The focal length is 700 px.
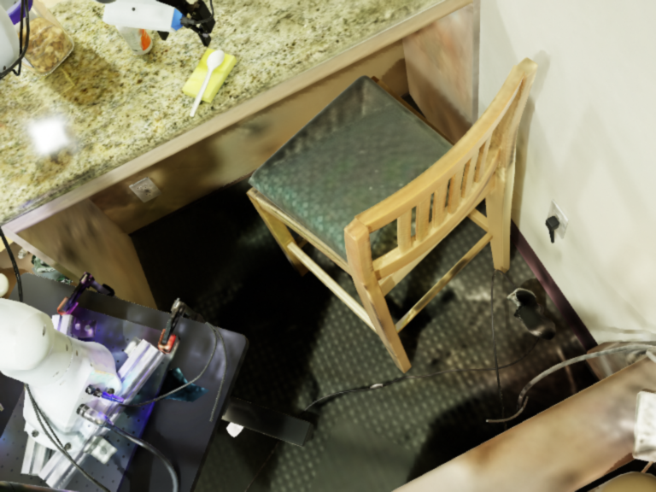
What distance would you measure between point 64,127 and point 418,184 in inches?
31.41

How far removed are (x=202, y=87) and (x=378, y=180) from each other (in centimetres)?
47.8

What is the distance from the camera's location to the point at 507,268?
2188mm

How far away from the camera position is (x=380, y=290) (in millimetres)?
1557

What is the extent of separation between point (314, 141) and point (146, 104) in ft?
1.48

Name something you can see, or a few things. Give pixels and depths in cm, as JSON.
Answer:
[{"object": "wooden chair", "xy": [354, 184], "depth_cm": 168.1}, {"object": "yellow green sponge", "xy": [214, 79], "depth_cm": 145.2}]

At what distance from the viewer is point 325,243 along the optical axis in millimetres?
1701

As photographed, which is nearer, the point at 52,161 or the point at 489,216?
the point at 52,161

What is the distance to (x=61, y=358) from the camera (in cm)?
127.6

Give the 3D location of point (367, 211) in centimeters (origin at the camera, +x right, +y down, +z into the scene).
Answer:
(6.9, -6.0, 120.9)

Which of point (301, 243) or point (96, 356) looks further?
point (301, 243)

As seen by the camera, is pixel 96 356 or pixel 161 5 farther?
pixel 96 356

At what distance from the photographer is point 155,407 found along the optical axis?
1.45 metres

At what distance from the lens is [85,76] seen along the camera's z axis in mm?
1550

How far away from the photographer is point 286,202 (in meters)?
1.74

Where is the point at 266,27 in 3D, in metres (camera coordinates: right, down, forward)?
(-0.132, -0.473, 1.509)

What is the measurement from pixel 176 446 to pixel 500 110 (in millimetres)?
907

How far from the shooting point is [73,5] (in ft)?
5.40
